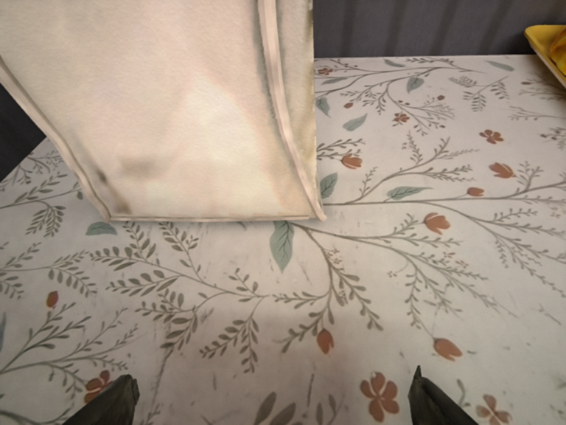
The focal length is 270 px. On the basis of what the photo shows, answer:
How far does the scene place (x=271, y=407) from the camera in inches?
4.62

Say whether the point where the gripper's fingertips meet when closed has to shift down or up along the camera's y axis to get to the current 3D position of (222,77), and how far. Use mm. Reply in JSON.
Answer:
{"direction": "up", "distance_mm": 115}

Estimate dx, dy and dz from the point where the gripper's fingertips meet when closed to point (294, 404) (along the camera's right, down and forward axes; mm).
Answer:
(7, 25, 28)

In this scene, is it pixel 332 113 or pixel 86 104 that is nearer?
pixel 86 104

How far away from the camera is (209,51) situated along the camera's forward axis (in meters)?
0.105

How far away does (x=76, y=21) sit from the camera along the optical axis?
100mm

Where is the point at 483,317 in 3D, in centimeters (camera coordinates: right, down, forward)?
(10.0, 5.2, 13.5)

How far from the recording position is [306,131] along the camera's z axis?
0.407ft

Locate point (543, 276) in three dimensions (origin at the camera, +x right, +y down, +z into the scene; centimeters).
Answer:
(14.1, 3.4, 14.6)

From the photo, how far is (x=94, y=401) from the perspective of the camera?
0.243 ft

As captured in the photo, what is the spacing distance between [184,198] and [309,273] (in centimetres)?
8.9

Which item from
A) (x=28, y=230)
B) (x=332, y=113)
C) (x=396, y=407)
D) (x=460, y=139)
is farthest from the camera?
(x=332, y=113)

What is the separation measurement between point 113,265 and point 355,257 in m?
0.147

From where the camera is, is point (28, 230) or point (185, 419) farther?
point (28, 230)

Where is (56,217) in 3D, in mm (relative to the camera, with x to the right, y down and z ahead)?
(-161, 3, 191)

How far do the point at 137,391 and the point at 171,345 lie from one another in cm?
4.5

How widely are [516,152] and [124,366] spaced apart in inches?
11.45

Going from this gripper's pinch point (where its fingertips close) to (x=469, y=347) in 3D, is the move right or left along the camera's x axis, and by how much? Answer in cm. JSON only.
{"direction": "right", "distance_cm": 9.1}

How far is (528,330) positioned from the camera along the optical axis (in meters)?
0.130

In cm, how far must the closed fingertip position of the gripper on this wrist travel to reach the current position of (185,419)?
5.7

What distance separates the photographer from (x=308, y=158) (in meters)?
0.137

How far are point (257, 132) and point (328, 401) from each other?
0.412 feet

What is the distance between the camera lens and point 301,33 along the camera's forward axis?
0.093 metres

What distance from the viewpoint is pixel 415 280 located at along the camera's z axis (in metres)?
0.148

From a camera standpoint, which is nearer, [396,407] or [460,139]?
[396,407]

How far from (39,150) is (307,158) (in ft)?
0.831

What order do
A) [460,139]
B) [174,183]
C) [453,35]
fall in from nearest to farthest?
[174,183], [460,139], [453,35]
